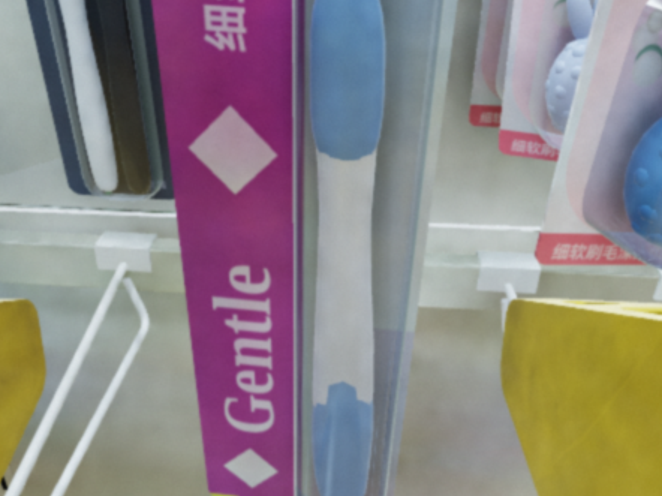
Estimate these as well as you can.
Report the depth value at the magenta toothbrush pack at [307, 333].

Around 4.2 inches.

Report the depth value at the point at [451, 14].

Around 3.5 inches.

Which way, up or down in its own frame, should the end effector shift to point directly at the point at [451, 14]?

Up.

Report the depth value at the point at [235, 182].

Around 4.2 inches.

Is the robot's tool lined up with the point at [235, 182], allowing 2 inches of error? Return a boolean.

True

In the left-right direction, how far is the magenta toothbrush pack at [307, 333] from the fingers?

Right 0.2 inches.

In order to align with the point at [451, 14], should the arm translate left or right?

Right.

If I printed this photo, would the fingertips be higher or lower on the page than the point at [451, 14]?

Lower.

